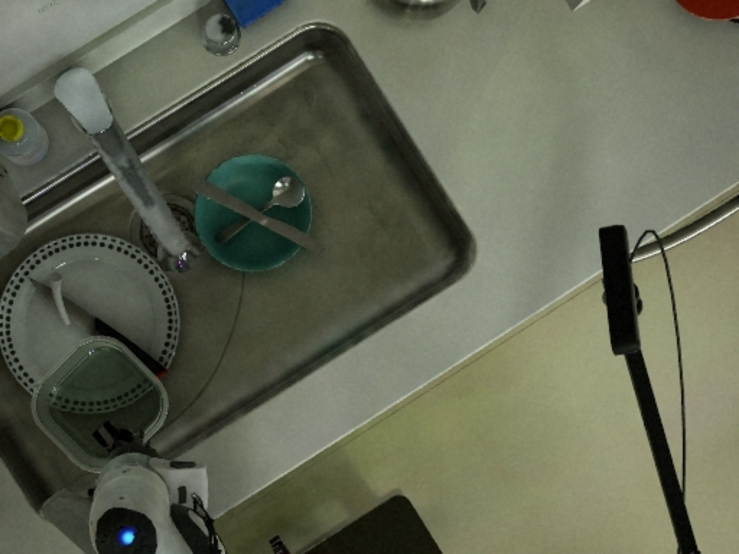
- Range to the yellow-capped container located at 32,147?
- ~2.53 m
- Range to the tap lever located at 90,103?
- ~2.47 m
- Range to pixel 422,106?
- ~2.70 m
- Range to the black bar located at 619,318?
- ~2.27 m
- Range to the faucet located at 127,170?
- ~2.56 m
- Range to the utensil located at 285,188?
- ~2.78 m
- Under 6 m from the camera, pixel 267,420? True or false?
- true
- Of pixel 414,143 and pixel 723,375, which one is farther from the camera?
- pixel 723,375
